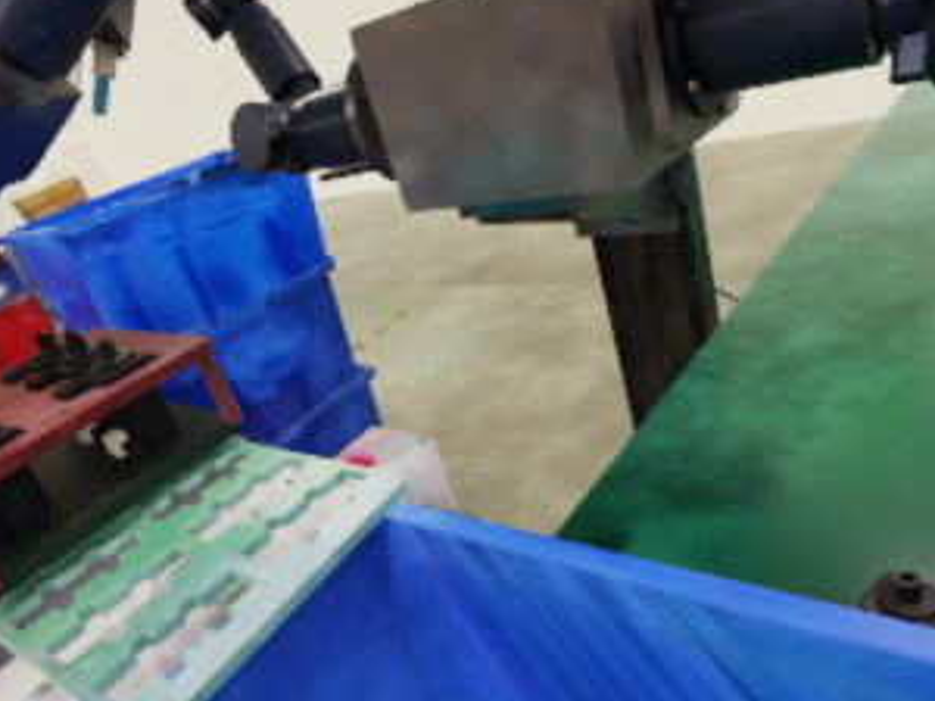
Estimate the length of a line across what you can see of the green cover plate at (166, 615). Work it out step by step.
Real size ≈ 19.5 cm
Opposite edges: (62, 692), (292, 451)
Size in pixels = √((292 − 62)² + (692 − 451)²) = 333 px
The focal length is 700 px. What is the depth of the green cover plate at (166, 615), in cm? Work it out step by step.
Depth = focal length × real size ÷ size in pixels = 700 × 19.5 ÷ 333 = 41.0 cm
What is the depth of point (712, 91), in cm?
59.7
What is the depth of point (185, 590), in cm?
39.2
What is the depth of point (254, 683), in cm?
36.7
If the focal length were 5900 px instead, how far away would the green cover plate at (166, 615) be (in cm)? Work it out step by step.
Depth = focal length × real size ÷ size in pixels = 5900 × 19.5 ÷ 333 = 345.5 cm
